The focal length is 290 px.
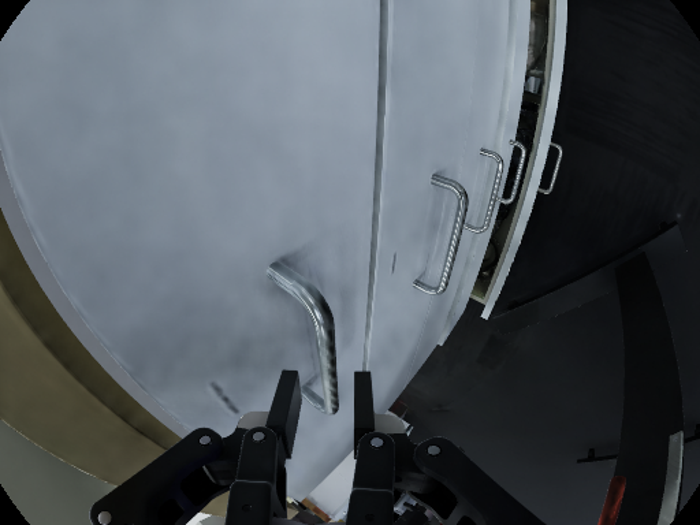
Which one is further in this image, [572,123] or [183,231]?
[572,123]

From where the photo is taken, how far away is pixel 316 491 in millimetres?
1165

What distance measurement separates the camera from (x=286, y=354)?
143 mm

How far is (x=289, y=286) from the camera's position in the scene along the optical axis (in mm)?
102

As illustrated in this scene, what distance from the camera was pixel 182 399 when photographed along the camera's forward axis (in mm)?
95

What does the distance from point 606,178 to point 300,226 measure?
782 millimetres

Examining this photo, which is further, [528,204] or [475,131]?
[528,204]

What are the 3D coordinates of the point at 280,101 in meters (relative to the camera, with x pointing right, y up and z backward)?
(-0.022, 0.052, -0.081)

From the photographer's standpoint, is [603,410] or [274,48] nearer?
[274,48]

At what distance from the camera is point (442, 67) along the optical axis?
5.71 inches

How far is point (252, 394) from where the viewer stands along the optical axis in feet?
0.43

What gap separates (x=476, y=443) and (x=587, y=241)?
1366 millimetres

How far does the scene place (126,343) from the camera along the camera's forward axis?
2.71 inches

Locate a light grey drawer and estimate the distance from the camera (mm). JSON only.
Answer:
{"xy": [419, 201], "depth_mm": 193}

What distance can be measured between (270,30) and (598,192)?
804mm

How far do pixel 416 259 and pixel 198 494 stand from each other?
0.717 ft

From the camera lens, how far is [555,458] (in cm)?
96.6

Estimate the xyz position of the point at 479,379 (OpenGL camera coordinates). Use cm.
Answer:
(57.4, -51.9, -110.6)
